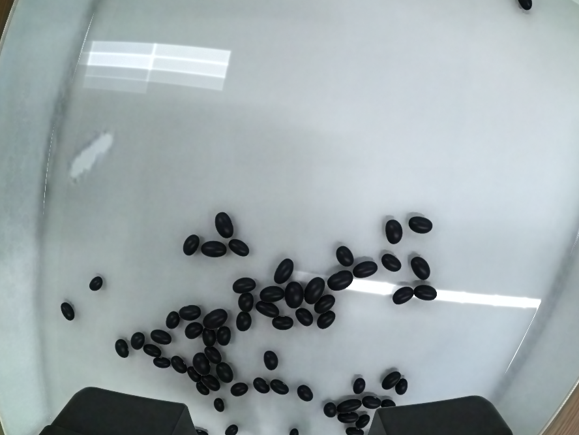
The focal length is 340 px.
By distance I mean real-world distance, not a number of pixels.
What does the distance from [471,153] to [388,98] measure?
0.037 metres

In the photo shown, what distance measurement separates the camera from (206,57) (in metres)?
0.108

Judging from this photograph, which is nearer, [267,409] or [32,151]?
[32,151]

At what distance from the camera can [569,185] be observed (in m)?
0.112

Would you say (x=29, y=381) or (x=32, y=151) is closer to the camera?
(x=32, y=151)

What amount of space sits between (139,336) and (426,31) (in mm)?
163

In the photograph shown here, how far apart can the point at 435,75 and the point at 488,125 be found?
27mm

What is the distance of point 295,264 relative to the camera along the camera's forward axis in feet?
0.401

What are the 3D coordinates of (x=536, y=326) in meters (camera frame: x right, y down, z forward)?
(0.114, 0.052, 0.124)

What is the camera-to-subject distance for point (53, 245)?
12.5 cm

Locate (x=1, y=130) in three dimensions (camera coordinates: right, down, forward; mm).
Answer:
(-106, -31, 91)

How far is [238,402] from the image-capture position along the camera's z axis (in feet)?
0.451

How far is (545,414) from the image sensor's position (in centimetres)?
10.5

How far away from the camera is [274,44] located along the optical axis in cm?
10.6

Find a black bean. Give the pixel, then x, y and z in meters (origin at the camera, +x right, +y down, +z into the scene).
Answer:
[208,322], at (-0.030, 0.039, 0.123)

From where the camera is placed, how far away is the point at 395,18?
103 mm

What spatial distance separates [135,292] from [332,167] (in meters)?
0.092
